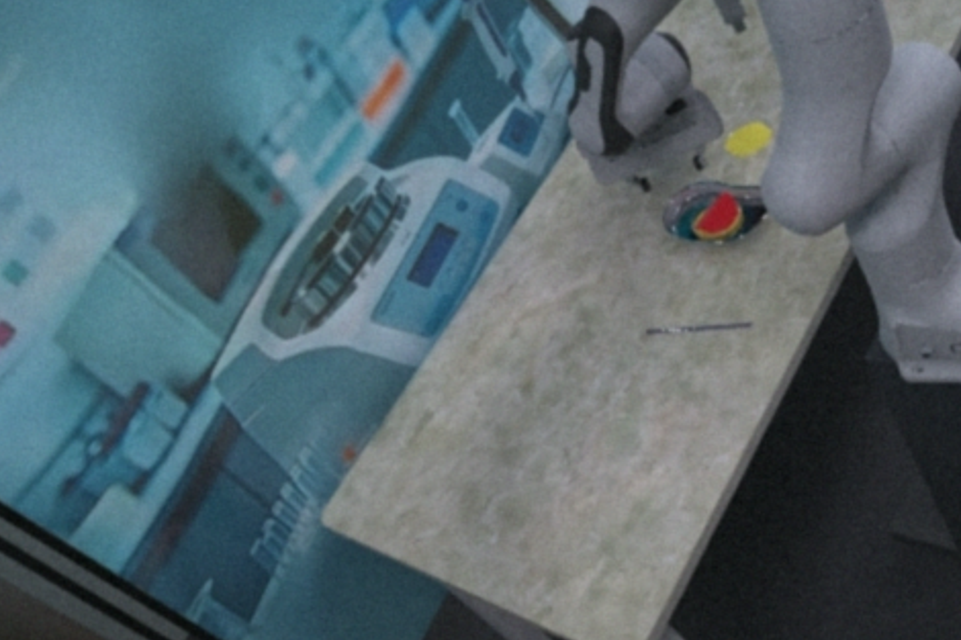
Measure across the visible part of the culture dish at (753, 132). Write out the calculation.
Physical size ~ 8.8 cm
Edge pixels: (723, 148), (771, 124)
Size in the image = sqrt((771 - 723)**2 + (148 - 124)**2) = 54 px
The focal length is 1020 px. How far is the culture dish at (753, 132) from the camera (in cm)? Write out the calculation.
Distance from the camera = focal length * physical size / size in the image = 1020 * 8.8 / 54 = 166.2 cm
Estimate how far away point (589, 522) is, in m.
1.430
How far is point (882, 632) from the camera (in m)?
1.854
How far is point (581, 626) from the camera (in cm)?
133.1
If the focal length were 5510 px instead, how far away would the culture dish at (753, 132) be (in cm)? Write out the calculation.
Distance from the camera = focal length * physical size / size in the image = 5510 * 8.8 / 54 = 897.9 cm
